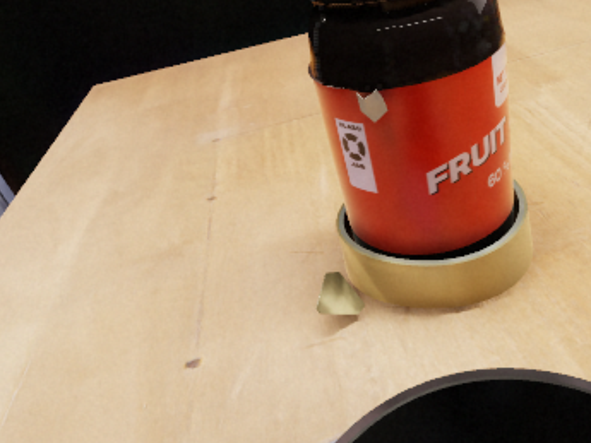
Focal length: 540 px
**What's the z-distance of the beige tape roll at (370, 276) from the camera (cm)?**
Around 21.7 cm

**Distance between pixel (406, 317) and pixel (134, 277) please
(Unit: cm)**
Around 14.9 cm

**Where along the depth axis is pixel (230, 336), counting from the camera (cm)?**
Around 23.6 cm

